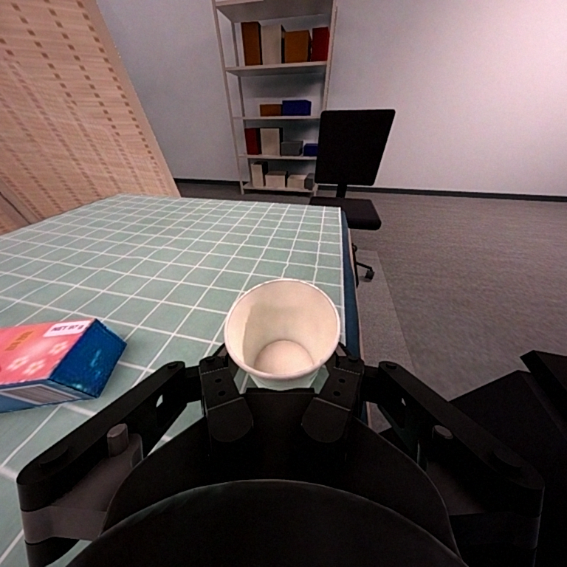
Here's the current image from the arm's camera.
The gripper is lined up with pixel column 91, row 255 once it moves 34 cm left and 9 cm up.
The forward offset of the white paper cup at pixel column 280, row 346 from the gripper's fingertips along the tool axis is 3 cm.
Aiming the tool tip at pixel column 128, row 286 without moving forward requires 22 cm left and 4 cm up.
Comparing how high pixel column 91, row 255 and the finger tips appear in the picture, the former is higher.
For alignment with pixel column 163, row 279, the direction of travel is left.
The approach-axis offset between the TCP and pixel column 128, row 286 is 11 cm.
